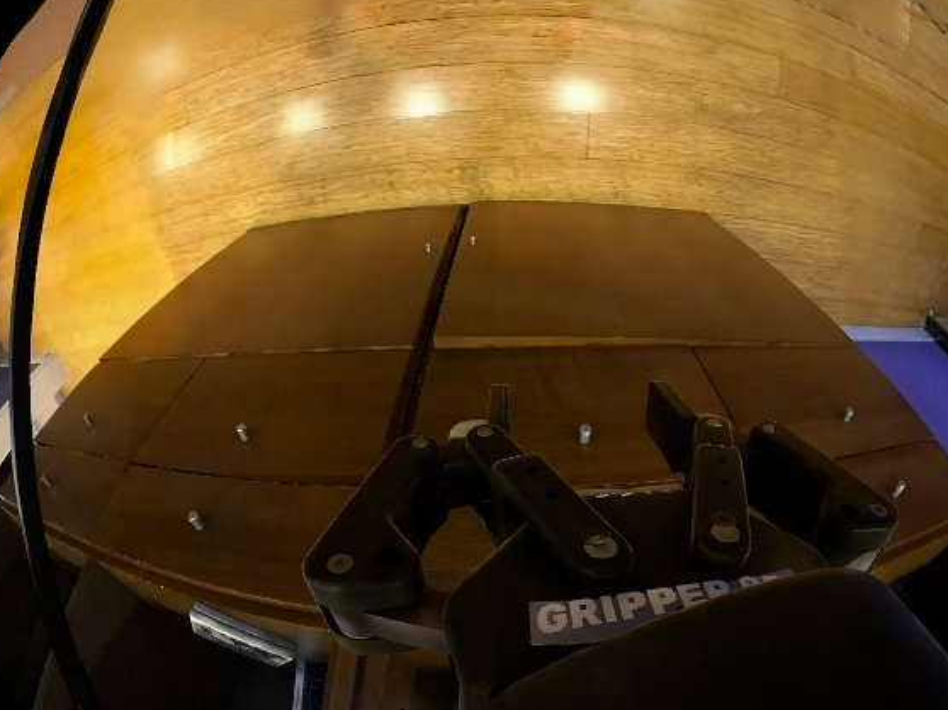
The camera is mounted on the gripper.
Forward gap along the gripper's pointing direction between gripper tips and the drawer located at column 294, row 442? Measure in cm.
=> 19.8
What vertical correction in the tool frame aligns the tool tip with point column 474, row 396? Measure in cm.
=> 11.7 down
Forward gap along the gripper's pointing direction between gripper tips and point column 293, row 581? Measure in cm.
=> 4.4
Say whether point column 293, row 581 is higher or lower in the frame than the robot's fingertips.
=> lower
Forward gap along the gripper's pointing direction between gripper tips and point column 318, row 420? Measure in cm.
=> 23.1
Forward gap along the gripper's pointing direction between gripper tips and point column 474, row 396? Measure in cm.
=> 26.6
